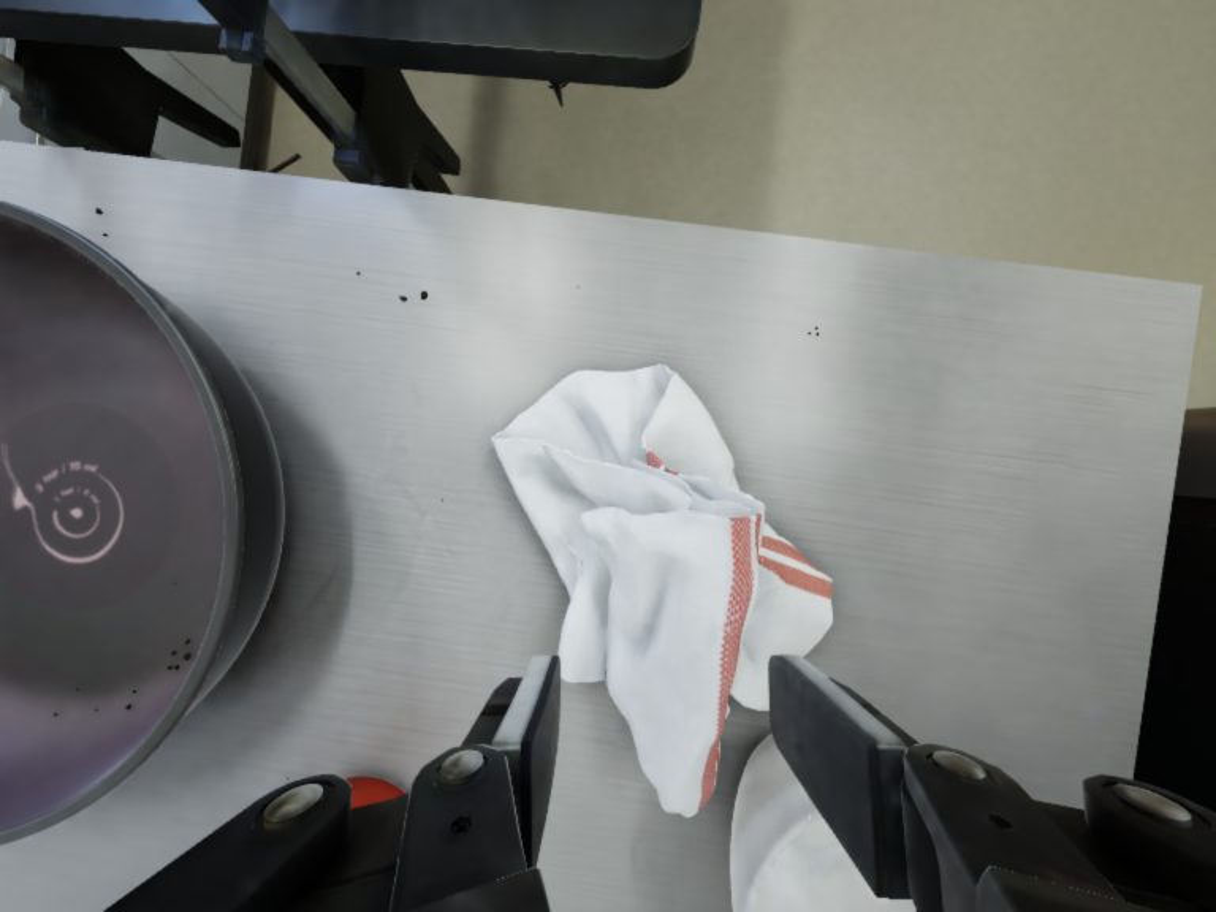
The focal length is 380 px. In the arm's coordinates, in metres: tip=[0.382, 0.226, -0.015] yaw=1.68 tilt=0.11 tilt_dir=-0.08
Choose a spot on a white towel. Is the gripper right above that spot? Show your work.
White towel: at (665, 577)
Where the gripper would land: (643, 596)
Error right in the image ≈ 0.008 m
Error up in the image ≈ 0.011 m
Image right, in the arm's axes = (cos(yaw), sin(yaw)) = (cos(1.68), sin(1.68)) = (-0.109, 0.994)
Image up, in the arm's axes = (-sin(yaw), cos(yaw)) = (-0.994, -0.109)
Move = error right × image right + error up × image up = 0.008 × (-0.109, 0.994) + 0.011 × (-0.994, -0.109) = (-0.012, 0.007) m
New position = tip + move = (0.382, 0.226) + (-0.012, 0.007) = (0.370, 0.233) m
Length of the move = √((-0.012)² + 0.007²) = 0.014 m
Lined up (within 0.02 m)? 0.014 < 0.02, so yes
